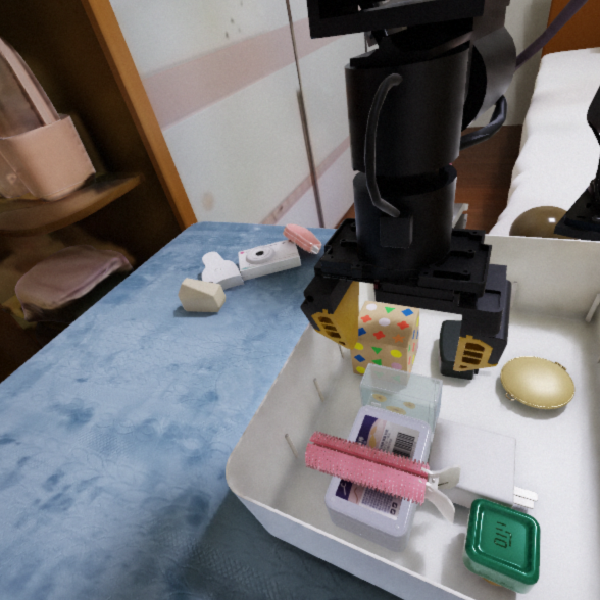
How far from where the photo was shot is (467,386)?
35.7cm

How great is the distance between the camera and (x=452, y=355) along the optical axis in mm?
359

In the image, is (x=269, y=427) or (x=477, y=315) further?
(x=269, y=427)

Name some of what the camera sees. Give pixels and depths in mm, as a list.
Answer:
- gold round compact mirror [517, 381]: 333 mm
- pink roller [349, 456]: 265 mm
- beige block [210, 301]: 505 mm

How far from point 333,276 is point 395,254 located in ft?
0.152

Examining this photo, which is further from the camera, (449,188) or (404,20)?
(449,188)

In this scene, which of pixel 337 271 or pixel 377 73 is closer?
pixel 377 73

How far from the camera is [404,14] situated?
15.5 cm

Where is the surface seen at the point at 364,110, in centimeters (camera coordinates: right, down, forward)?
(3.1, -8.9, 17.8)

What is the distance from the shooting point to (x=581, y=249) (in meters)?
0.357

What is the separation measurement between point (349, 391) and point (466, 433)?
0.117m

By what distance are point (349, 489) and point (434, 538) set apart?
2.71 inches

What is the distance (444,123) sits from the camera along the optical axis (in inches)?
6.88

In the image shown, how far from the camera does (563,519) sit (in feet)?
0.863

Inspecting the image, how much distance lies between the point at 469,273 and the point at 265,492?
0.730ft

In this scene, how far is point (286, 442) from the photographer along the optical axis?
1.037 ft

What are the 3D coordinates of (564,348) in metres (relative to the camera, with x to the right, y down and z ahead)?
(0.260, 0.048, 0.369)

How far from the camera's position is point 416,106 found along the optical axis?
16.7 centimetres
